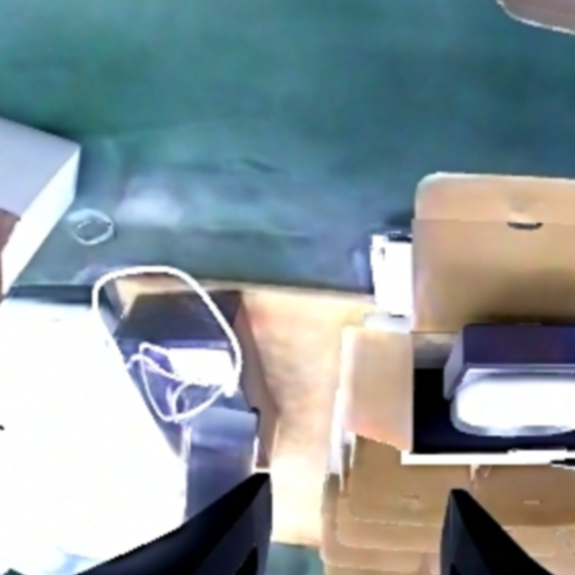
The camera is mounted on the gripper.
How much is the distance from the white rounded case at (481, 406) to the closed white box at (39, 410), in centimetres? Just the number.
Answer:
40
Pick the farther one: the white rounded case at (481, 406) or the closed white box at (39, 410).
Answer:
closed white box
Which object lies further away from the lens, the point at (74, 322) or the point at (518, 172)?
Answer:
point at (74, 322)
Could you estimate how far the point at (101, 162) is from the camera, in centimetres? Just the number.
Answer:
47
